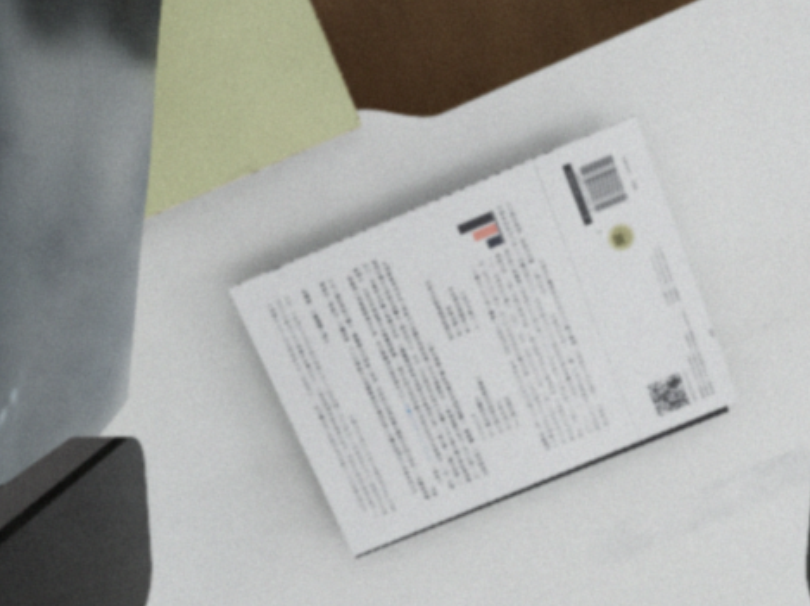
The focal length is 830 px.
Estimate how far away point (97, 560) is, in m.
0.086
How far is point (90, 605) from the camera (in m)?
0.084
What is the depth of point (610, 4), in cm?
118.5
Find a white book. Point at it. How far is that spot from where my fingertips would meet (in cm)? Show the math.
Where the fingertips would meet: at (478, 502), depth ≈ 10.5 cm
White book: at (579, 358), depth ≈ 50.1 cm
Forward = object depth - fingertip depth = 50.1 - 10.5 = 39.6 cm
Right of the fingertips ≈ 8.2 cm
Down from the fingertips ≈ -0.9 cm
Total distance = √(forward² + right² + down²) = √(39.6² + 8.2² + (-0.9)²) = 40.5 cm
